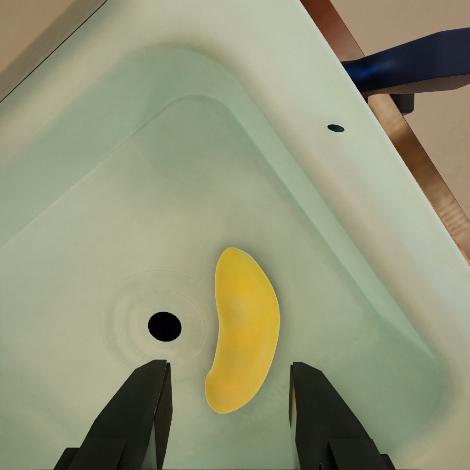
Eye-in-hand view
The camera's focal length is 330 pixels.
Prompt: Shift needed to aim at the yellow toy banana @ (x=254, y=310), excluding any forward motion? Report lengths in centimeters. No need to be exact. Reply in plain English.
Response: The in-plane displacement between the gripper axis and the yellow toy banana @ (x=254, y=310) amounts to 1 centimeter to the right and 2 centimeters up.

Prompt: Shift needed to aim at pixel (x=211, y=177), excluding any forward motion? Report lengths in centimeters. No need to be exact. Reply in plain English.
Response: The in-plane displacement between the gripper axis and pixel (x=211, y=177) amounts to 1 centimeter to the left and 7 centimeters up.

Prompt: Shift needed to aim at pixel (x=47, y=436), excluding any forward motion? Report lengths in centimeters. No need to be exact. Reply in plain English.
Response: The in-plane displacement between the gripper axis and pixel (x=47, y=436) amounts to 10 centimeters to the left and 7 centimeters down.

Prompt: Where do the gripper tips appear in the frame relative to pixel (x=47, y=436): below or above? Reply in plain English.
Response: In the frame, the gripper tips are above pixel (x=47, y=436).

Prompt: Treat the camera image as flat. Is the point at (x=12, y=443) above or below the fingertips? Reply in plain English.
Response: The point at (x=12, y=443) appears below the fingertips in the camera image.

